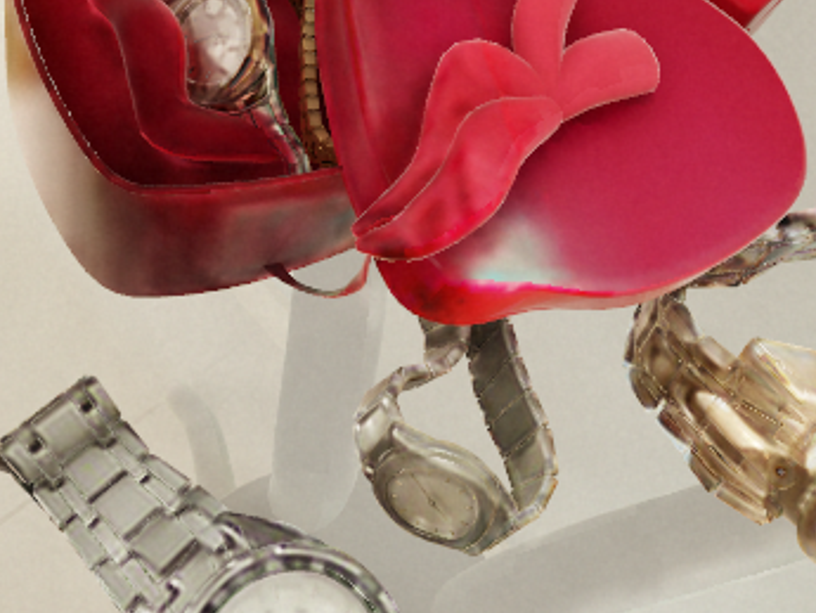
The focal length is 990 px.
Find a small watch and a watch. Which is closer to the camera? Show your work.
Small watch: pixel (436, 505), depth ~ 20.6 cm
Watch: pixel (218, 60), depth ~ 23.0 cm
Depths: 20.6 < 23.0
Closer: small watch
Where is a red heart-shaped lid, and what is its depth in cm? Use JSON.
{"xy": [646, 164], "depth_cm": 22.5}
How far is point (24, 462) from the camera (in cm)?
19.0
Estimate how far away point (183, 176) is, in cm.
23.2
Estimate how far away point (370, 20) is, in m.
0.207
